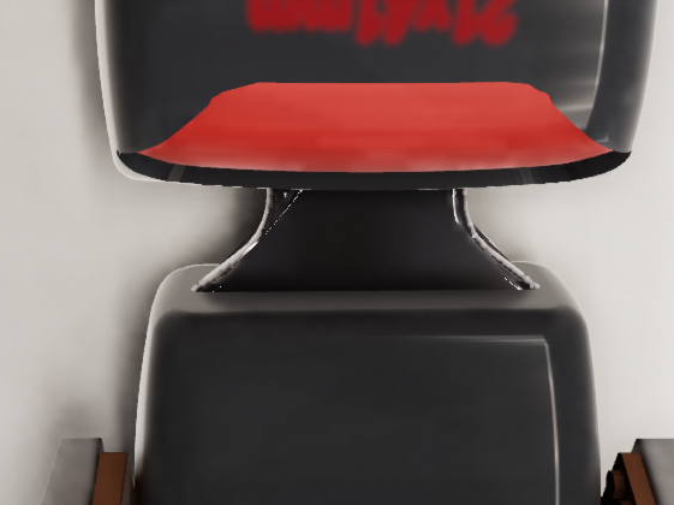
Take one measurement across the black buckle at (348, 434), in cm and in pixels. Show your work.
True span ≈ 4.7 cm
Opposite edges: (135, 434), (599, 434)
Apparent span = 599 − 135 = 464 px
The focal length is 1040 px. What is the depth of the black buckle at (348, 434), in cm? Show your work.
Distance from the camera = focal length × true span ÷ apparent span = 1040 × 4.7 ÷ 464 = 10.5 cm
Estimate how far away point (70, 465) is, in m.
0.111
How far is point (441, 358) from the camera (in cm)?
10.5
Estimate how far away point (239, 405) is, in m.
0.105
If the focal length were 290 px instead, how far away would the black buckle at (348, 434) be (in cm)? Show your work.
Distance from the camera = focal length × true span ÷ apparent span = 290 × 4.7 ÷ 464 = 2.9 cm
